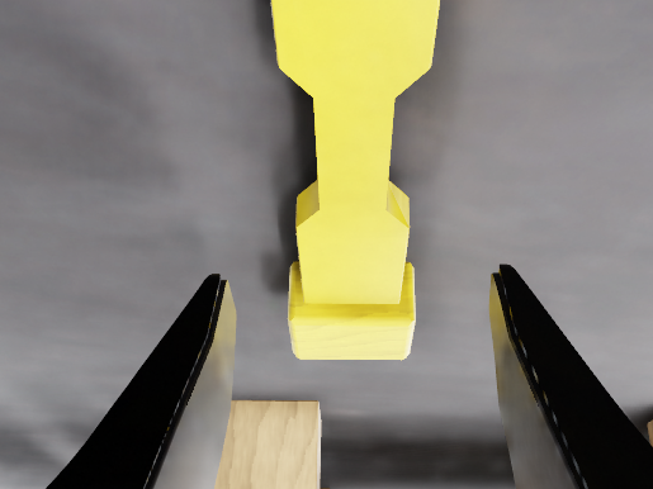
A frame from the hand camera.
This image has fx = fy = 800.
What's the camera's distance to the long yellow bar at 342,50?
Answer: ~9.1 centimeters
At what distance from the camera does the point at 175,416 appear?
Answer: ~9.5 centimeters
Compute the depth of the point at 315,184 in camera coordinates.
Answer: ~12.5 centimeters
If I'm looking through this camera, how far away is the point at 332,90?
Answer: ~9.8 centimeters
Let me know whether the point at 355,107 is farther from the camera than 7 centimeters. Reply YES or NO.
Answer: YES
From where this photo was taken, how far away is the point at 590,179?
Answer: ~12.9 centimeters
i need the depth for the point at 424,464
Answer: ~32.4 centimeters
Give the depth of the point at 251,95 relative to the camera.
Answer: ~11.2 centimeters
